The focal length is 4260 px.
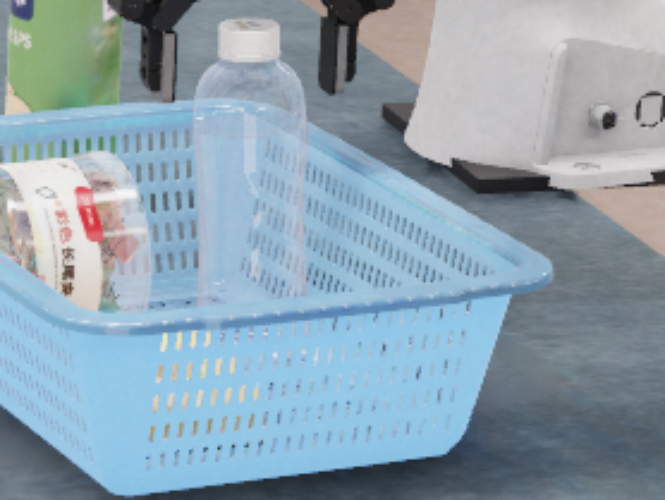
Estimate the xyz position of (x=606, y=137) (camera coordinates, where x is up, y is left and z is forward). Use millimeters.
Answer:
(68, -165, 2572)

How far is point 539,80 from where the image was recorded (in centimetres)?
254.1

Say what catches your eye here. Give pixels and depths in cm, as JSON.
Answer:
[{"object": "blue basket", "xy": [39, 340], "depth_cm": 203.2}, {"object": "clear bottle", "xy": [242, 261], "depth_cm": 217.9}]

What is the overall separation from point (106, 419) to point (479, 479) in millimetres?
195

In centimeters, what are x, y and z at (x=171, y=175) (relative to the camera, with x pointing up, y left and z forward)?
(4.0, 8.8, 231.1)

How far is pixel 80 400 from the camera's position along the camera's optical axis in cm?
200.4

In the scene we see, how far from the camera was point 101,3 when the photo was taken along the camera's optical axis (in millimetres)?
2392

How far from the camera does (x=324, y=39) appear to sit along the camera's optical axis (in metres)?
2.195

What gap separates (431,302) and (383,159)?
1.937ft

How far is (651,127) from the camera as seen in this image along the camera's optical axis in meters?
2.587

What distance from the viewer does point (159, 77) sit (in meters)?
2.156

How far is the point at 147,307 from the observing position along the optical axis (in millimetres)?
2286

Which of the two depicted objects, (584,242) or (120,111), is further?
(584,242)

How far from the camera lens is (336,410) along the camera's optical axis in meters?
2.046

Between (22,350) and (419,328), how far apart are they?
0.192m

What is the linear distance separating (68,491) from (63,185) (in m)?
0.211
